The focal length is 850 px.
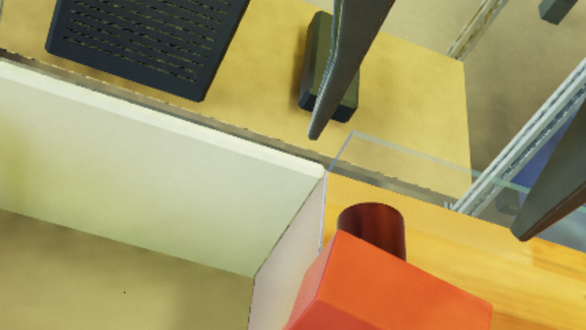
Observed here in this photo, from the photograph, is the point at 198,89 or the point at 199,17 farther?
the point at 198,89

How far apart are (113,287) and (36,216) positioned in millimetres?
50

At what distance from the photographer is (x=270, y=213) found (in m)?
0.40

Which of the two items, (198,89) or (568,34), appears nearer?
(198,89)

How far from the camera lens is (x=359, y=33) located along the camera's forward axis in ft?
0.76

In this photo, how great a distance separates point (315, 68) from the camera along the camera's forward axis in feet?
3.03

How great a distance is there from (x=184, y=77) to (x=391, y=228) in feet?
1.78

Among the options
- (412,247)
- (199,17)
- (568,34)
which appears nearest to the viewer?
(412,247)

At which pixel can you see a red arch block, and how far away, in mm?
(416, 326), 271 mm

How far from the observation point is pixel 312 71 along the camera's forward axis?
3.024 ft

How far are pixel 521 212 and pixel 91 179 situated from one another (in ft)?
0.66

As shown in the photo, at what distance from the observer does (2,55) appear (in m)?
0.84

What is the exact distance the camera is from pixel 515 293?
1.242ft

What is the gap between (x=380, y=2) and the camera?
0.22m

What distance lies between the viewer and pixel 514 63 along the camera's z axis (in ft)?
4.75

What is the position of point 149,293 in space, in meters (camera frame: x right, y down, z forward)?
(-0.068, 0.061, 0.419)

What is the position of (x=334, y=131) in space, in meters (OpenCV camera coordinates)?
(0.046, -0.037, 0.930)

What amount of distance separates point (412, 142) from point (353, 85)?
100 millimetres
